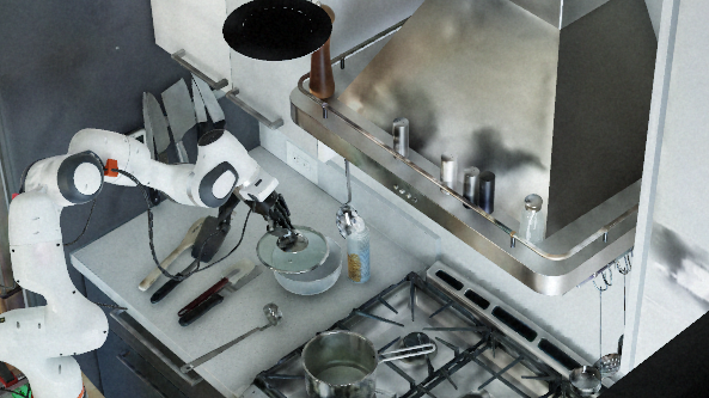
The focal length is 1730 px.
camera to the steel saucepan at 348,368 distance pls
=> 4.02 metres.
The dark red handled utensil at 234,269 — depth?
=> 4.33 metres.
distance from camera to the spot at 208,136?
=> 3.98 metres.
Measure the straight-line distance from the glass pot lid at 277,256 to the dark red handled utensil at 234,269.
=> 0.22 metres.
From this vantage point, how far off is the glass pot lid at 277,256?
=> 4.15 metres.
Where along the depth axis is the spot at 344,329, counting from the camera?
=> 4.12 metres.
